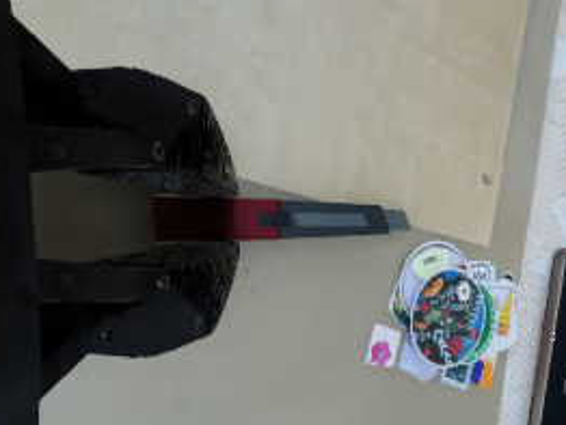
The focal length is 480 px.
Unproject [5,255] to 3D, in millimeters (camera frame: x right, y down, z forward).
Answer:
(-37, 8, 74)

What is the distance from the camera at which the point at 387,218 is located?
9.76 inches

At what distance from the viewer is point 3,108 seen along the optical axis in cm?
7.6

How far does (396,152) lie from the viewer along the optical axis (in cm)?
26.5

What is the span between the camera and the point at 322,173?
0.800 ft

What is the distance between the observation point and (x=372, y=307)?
0.841ft

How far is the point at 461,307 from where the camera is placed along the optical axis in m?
0.274

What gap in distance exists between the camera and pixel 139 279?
12.5 cm

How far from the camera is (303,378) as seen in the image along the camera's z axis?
0.236 m

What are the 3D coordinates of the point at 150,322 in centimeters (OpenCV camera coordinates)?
(-3.2, 3.1, 12.8)

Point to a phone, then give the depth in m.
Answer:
(562, 326), 0.320 m

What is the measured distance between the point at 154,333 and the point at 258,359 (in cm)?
10.7

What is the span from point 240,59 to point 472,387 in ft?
0.783

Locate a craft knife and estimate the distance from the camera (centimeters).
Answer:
[178, 218], 19.5 centimeters
